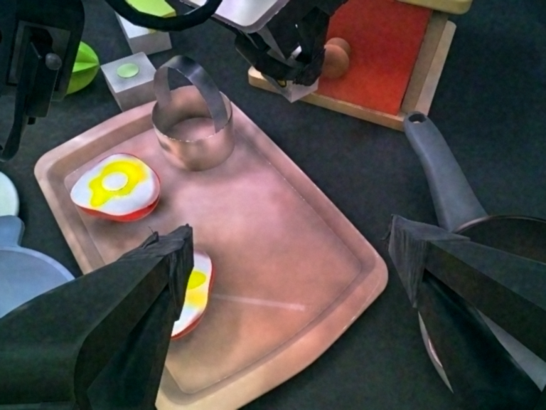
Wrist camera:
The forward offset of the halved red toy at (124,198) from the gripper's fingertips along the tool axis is 4 in.
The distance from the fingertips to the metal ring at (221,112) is 6 in.
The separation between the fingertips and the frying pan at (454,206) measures 6 in.
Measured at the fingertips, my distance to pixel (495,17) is 16 in.
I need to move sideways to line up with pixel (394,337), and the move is 3 in to the right.
